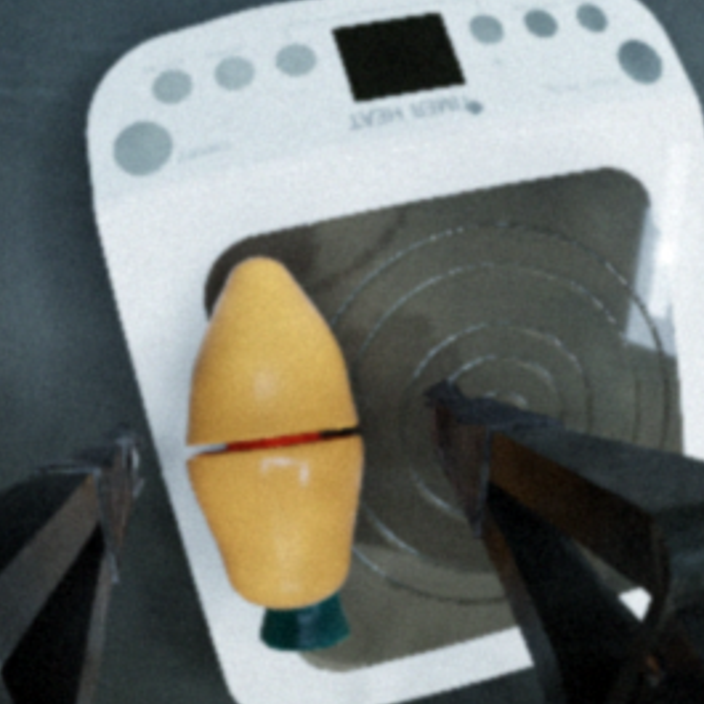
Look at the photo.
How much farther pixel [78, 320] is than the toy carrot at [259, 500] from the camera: 59 mm.
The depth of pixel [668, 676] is 77 mm.
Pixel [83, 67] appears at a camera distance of 185 mm.
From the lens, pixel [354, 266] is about 169 mm away.
